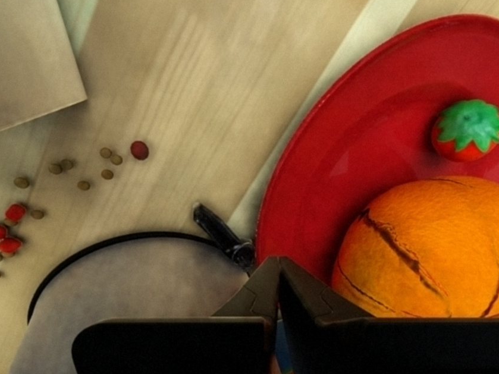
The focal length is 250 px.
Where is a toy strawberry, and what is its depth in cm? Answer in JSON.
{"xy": [476, 120], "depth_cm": 16.3}
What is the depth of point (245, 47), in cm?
12.9
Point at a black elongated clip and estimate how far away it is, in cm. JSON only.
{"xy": [244, 255], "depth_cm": 18.8}
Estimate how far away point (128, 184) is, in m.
0.14
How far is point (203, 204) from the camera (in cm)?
16.4
